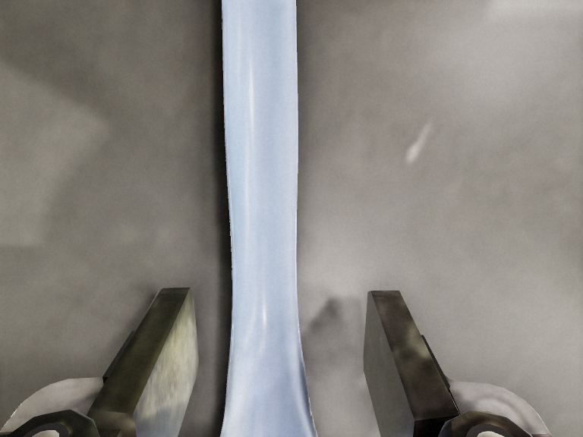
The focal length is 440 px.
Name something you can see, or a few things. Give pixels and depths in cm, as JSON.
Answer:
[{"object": "blue utensil", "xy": [264, 212], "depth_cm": 9.9}]

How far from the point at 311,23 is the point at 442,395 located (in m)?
0.083

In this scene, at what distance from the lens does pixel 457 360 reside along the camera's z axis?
109 millimetres

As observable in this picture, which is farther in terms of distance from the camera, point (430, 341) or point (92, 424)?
point (430, 341)

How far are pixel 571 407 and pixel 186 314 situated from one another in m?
0.097

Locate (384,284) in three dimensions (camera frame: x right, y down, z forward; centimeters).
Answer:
(2.3, 1.6, 10.7)

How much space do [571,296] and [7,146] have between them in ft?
0.461

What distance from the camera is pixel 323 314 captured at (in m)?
0.108

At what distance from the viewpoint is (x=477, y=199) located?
0.106m

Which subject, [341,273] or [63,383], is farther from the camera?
[341,273]

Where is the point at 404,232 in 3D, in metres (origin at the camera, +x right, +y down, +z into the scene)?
(0.027, 0.003, 0.106)

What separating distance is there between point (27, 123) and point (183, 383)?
0.071 meters

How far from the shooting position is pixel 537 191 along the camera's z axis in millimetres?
106

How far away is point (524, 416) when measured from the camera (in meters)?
0.063

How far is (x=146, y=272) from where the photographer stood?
0.350 feet

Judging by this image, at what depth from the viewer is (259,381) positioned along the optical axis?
0.103 meters

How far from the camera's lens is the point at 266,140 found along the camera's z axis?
9.9 cm
